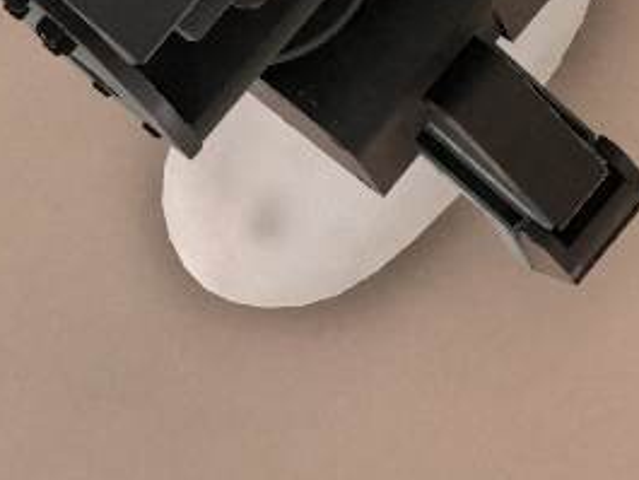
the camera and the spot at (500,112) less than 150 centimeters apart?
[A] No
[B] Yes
B
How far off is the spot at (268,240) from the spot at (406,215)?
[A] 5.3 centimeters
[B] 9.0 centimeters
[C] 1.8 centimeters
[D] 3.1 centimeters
D
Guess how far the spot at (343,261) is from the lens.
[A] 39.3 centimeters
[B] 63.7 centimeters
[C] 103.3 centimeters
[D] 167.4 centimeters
C
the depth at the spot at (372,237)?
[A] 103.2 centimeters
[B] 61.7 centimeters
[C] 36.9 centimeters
A
